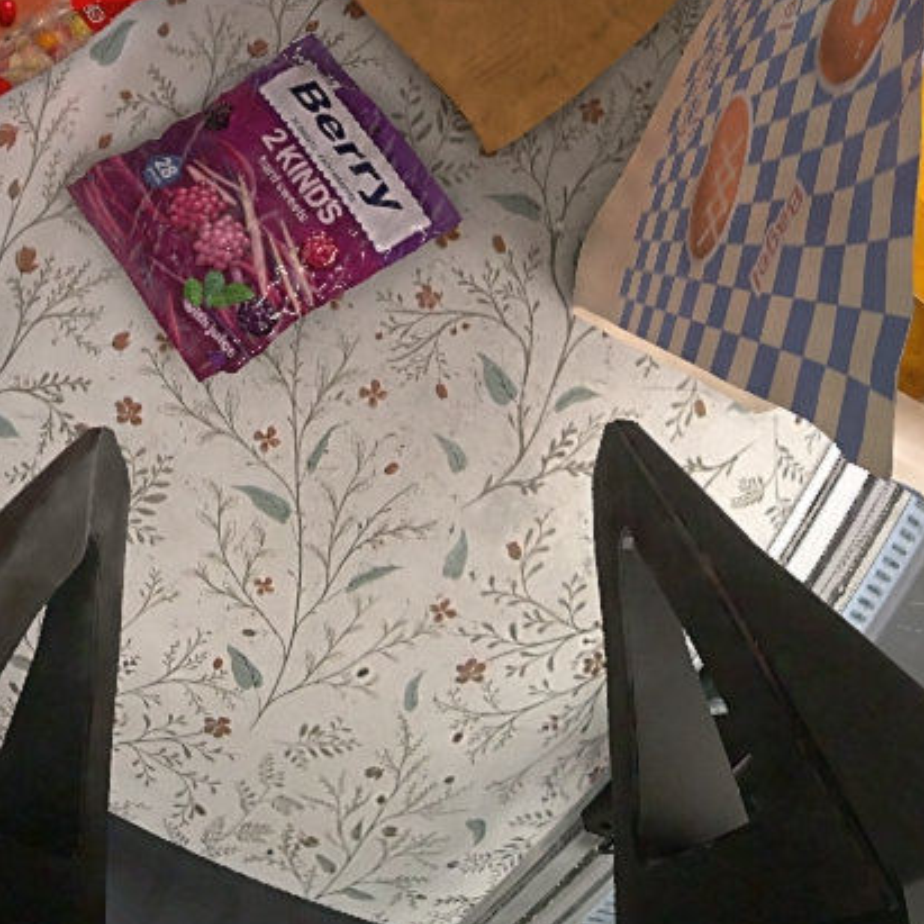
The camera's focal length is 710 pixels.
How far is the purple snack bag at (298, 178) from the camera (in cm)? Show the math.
Actual span ≈ 15.5 cm
Endpoints: (134, 289), (388, 119)
Span in pixels = √((388 − 134)² + (289 − 119)²) = 306 px
Distance = focal length × actual span / span in pixels = 710 × 15.5 / 306 = 36.0 cm
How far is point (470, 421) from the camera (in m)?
0.378
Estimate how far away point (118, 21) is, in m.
0.346
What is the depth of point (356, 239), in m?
0.337
